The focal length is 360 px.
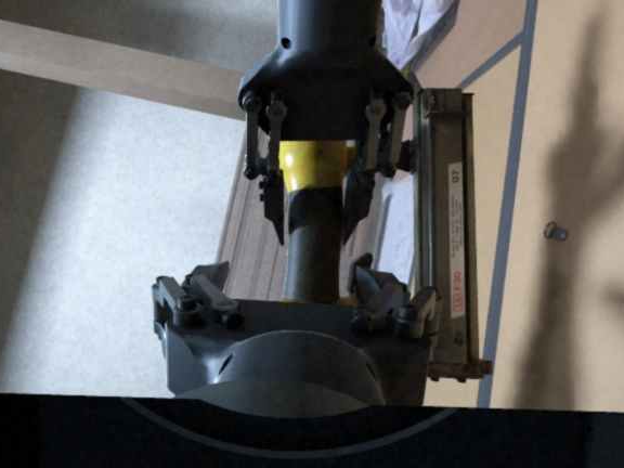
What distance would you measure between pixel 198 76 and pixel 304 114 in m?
0.98

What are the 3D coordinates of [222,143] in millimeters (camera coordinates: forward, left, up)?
(1700, 436, 436)

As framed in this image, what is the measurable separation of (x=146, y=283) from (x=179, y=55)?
1117mm

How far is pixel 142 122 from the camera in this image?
5.432 ft

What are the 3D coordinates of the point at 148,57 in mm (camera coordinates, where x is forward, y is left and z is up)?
(1018, 484, 521)

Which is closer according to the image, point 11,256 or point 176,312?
point 176,312

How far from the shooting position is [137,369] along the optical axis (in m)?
1.54

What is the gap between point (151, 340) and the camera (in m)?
1.57

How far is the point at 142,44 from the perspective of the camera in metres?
1.69

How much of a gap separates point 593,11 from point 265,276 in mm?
829

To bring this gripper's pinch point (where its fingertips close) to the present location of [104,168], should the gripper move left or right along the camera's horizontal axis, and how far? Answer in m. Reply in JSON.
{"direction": "left", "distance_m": 0.972}

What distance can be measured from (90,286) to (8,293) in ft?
1.22

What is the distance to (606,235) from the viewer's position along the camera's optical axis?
253 mm

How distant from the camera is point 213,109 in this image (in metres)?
1.08

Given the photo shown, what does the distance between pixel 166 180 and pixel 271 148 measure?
1.61 meters

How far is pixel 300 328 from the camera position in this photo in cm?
12.8

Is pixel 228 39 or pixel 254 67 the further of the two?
pixel 228 39

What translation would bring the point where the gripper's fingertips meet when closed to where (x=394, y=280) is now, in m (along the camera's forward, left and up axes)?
(-0.048, -0.056, -0.002)

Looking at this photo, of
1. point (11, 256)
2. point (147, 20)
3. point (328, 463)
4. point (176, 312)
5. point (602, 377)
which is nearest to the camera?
point (328, 463)

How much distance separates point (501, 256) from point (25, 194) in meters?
1.94

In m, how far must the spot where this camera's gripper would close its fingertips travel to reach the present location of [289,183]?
0.06

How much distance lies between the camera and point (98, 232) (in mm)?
1578

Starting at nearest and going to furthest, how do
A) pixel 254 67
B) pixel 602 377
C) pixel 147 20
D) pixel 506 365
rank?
1. pixel 254 67
2. pixel 602 377
3. pixel 506 365
4. pixel 147 20

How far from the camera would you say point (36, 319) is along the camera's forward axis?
1.50 m

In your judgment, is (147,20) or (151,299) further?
(147,20)

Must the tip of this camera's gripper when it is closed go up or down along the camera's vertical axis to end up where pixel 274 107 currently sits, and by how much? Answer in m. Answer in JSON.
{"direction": "up", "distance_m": 0.087}

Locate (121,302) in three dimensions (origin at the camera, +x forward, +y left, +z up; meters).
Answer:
(1.563, 0.873, -0.314)
